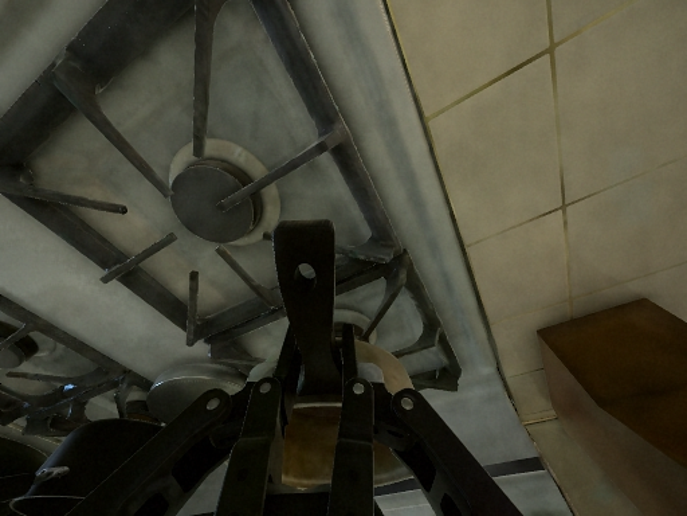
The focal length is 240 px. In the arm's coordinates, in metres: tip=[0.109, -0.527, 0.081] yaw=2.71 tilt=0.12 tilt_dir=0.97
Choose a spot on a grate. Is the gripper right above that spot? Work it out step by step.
Grate: at (395, 270)
Spot straight below the gripper: (334, 239)
Offset right in the image ≈ 0.060 m
Offset up in the image ≈ -0.011 m
Image right, in the arm's axes = (cos(yaw), sin(yaw)) = (cos(2.71), sin(2.71)) = (-0.908, 0.418)
Image up, in the arm's axes = (-sin(yaw), cos(yaw)) = (-0.418, -0.908)
Move = offset right · image right + offset up · image up = 0.060 · (-0.908, 0.418) + (-0.011) · (-0.418, -0.908) = (-0.050, 0.035) m
Goal = tip + move = (0.109, -0.527) + (-0.050, 0.035) = (0.059, -0.492) m
Distance to move = √((-0.050)² + 0.035²) = 0.061 m
Lined up (within 0.02 m)? 0.061 ≥ 0.02, so no
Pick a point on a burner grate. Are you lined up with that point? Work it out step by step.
Burner grate: at (44, 102)
Spot straight below the gripper: (334, 239)
Offset right in the image ≈ -0.184 m
Offset up in the image ≈ 0.120 m
Image right, in the arm's axes = (cos(yaw), sin(yaw)) = (cos(2.71), sin(2.71)) = (-0.908, 0.418)
Image up, in the arm's axes = (-sin(yaw), cos(yaw)) = (-0.418, -0.908)
Move = offset right · image right + offset up · image up = -0.184 · (-0.908, 0.418) + 0.120 · (-0.418, -0.908) = (0.117, -0.186) m
Goal = tip + move = (0.109, -0.527) + (0.117, -0.186) = (0.226, -0.713) m
Distance to move = √(0.117² + (-0.186)²) = 0.220 m
Lined up (within 0.02 m)? 0.220 ≥ 0.02, so no
